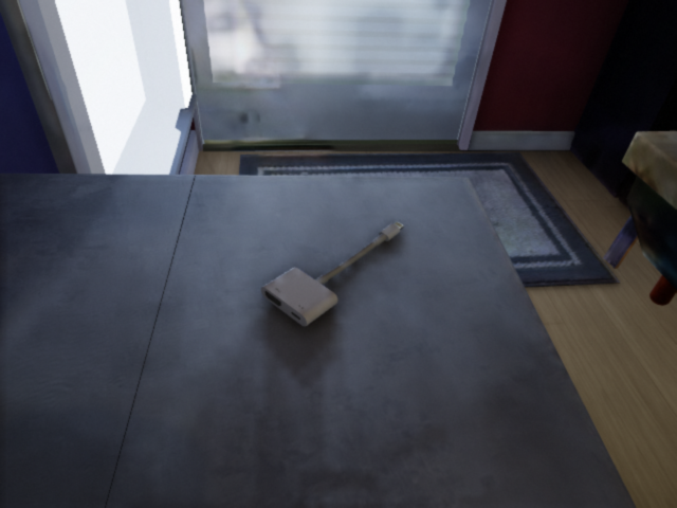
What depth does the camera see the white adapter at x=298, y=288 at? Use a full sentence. As far as I can tell, the white adapter at x=298, y=288 is 28 cm from the camera.
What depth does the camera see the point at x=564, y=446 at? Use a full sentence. As far as I can tell, the point at x=564, y=446 is 23 cm from the camera.
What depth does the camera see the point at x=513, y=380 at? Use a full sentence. As far as I can tell, the point at x=513, y=380 is 25 cm from the camera.
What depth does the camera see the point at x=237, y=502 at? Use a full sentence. As far as I can tell, the point at x=237, y=502 is 20 cm from the camera.
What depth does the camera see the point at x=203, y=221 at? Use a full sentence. As far as I can tell, the point at x=203, y=221 is 34 cm from the camera.
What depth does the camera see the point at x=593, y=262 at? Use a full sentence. As far as I can tell, the point at x=593, y=262 is 149 cm from the camera.
